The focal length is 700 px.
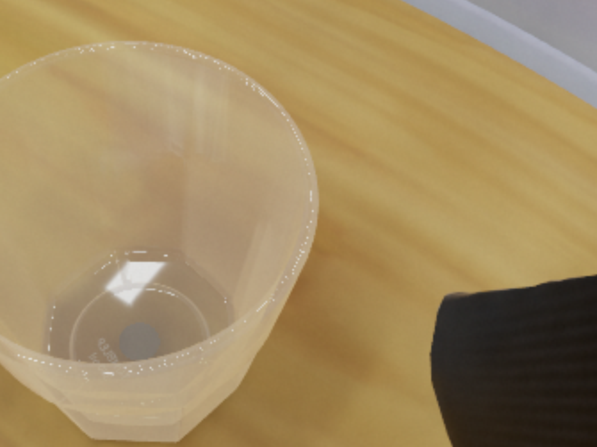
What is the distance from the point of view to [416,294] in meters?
0.238

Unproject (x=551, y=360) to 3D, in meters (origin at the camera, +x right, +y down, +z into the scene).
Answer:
(0.023, 0.012, 0.060)

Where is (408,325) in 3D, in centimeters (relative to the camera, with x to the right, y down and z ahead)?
(3.7, 3.4, 23.2)

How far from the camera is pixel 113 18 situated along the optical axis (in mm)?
291

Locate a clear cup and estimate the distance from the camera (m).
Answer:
[182,193], 0.200 m

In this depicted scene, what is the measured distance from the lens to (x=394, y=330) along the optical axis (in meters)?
0.230

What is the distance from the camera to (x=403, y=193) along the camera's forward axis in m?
0.260

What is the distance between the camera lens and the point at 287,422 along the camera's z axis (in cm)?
20.9

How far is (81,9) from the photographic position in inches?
11.51

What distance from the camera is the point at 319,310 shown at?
0.230 m

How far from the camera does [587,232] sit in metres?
0.263
